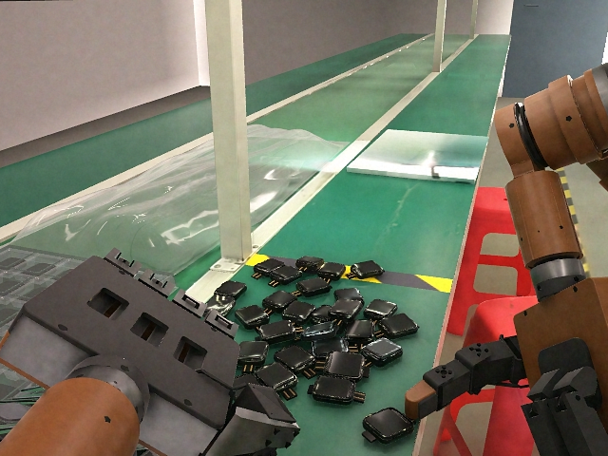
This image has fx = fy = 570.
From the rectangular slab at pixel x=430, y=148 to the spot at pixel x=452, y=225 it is 0.495 m.
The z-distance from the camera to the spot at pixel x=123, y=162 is 1.394 m.
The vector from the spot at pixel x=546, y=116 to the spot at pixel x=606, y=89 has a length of 0.052 m.
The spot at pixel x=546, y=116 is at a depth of 0.533 m.
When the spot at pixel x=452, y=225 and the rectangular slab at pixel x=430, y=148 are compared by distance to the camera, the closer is the spot at pixel x=452, y=225.
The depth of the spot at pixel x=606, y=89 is 0.506 m.
